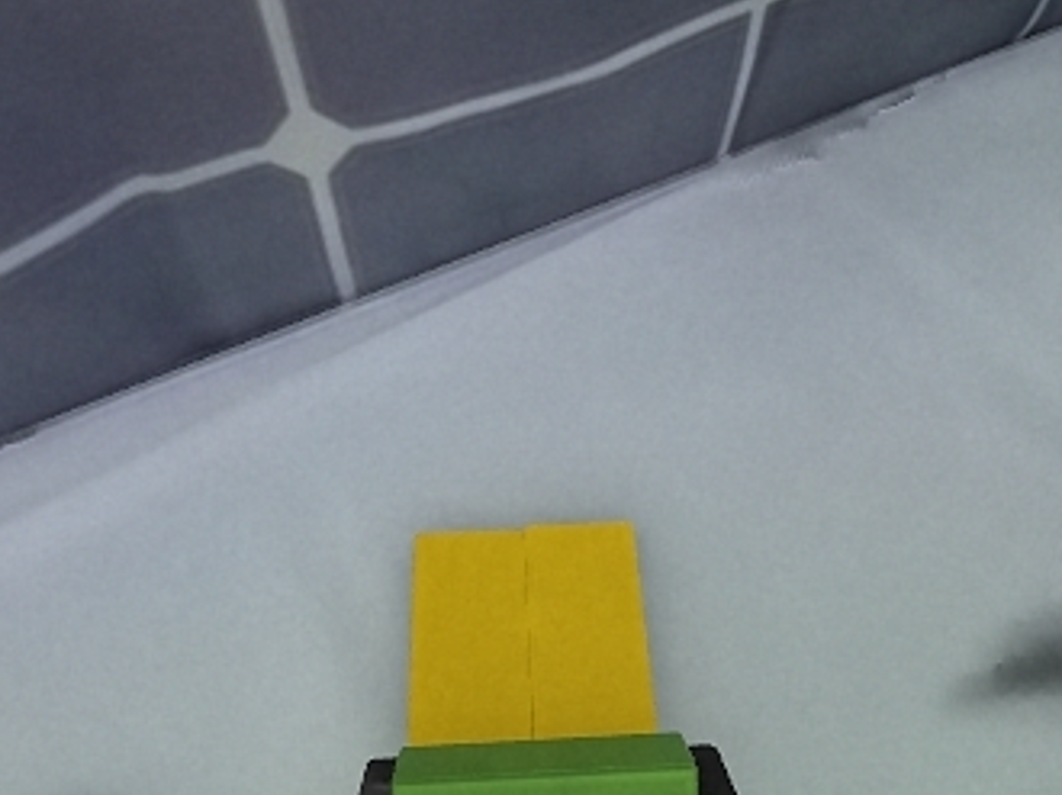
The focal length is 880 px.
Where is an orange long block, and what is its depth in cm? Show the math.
Location: (574, 680)
Opposite edges: (527, 633), (642, 627)
Apparent size = sqrt((642 - 527)^2 + (633 - 627)^2) = 115 px
Physical size: about 3.0 cm
Depth = focal length * physical size / apparent size = 880 * 3.0 / 115 = 23.0 cm
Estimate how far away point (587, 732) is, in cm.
21.3
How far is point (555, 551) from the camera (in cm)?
24.0
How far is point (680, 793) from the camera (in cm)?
17.2
